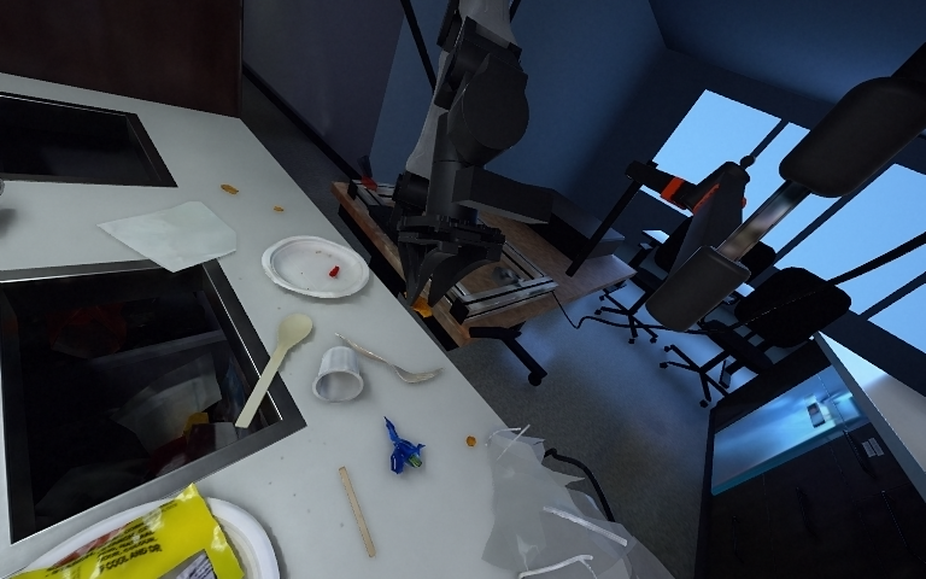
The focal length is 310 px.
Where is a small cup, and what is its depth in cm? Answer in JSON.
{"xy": [346, 384], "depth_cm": 35.5}
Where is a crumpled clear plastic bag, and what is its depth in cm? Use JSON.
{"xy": [555, 544], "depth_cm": 29.3}
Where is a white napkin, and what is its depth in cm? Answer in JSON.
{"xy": [174, 234], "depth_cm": 42.2}
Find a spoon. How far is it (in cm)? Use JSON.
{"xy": [294, 329], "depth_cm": 38.6}
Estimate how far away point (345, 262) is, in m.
0.525
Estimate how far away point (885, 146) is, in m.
0.100
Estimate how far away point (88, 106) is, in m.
0.568
